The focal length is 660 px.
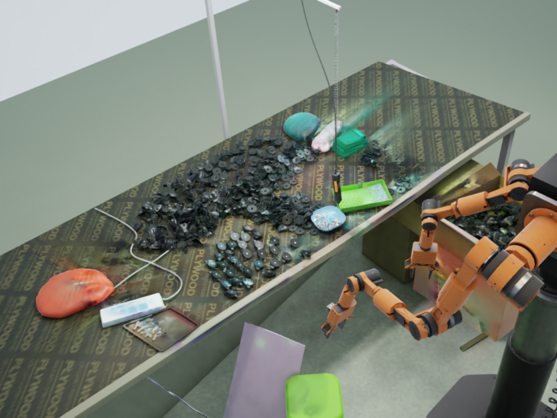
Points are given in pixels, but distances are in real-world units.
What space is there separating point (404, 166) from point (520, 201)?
608 millimetres

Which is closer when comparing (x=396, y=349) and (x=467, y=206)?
(x=467, y=206)

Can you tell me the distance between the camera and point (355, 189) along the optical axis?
3.093 metres

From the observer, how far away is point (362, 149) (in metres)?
3.337

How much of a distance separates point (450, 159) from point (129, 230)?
1568 millimetres

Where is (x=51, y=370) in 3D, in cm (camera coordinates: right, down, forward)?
(-84.3, 59.9, 246.1)

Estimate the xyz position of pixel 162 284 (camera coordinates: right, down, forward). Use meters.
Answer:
(-0.479, 0.311, 2.745)

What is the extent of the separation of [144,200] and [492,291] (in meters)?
1.699

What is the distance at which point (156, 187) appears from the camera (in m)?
3.212

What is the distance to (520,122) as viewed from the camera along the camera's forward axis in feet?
11.297

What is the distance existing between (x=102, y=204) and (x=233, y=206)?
0.639m

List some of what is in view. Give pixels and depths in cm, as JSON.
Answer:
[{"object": "shallow rectangular tray", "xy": [180, 324], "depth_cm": 258.1}, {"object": "white power box", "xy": [109, 315], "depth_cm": 260.0}, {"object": "red plastic bag", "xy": [73, 295], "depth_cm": 265.9}]

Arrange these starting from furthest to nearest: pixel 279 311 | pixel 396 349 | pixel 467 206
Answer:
pixel 279 311 → pixel 396 349 → pixel 467 206

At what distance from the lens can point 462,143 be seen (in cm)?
332.6

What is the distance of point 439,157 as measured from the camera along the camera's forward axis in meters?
3.252

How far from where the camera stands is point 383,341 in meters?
3.340

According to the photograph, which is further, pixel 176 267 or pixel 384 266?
pixel 384 266

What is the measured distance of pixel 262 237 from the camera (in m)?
2.914
